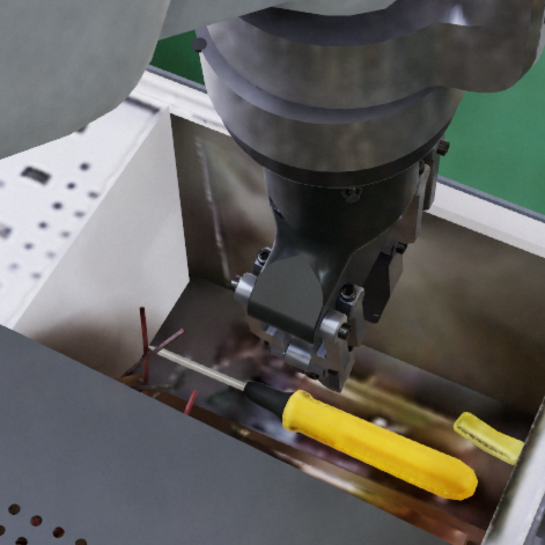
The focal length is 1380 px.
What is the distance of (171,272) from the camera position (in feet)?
2.182

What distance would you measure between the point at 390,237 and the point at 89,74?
0.284m

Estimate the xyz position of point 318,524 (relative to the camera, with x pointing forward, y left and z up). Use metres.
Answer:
(0.474, -0.016, -0.086)

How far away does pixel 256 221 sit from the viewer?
2.099 ft

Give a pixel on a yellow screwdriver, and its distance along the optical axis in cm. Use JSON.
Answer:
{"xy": [410, 461], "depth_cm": 63.3}

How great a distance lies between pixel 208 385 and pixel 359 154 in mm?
328

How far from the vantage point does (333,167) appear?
0.366 m

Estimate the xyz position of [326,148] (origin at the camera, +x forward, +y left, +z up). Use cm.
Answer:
(35.8, -1.4, 3.2)

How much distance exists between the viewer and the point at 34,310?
21.03 inches

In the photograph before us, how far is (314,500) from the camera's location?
0.479m

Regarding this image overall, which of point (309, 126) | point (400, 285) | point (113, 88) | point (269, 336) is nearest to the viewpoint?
point (113, 88)

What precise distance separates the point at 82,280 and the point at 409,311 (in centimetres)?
15.9

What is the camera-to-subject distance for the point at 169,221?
635 mm

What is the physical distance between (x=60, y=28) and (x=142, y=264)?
407mm

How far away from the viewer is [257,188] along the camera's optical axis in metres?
0.617

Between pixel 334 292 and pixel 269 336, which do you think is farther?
pixel 269 336

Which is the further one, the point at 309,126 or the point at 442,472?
the point at 442,472

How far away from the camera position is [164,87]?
1.916 ft
